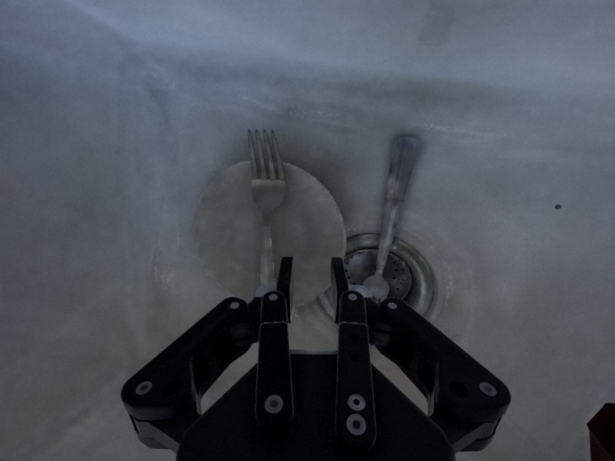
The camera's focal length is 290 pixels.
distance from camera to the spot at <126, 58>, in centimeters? Depth: 23.5 centimeters.
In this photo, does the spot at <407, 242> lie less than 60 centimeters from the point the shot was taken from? yes
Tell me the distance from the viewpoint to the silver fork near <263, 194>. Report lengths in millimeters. The camera is 240 millimeters from the silver fork near <263, 194>.
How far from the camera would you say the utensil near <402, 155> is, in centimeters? Around 23.7 centimeters.
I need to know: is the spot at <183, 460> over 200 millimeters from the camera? no
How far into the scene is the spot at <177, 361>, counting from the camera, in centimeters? Close to 10.8 centimeters.
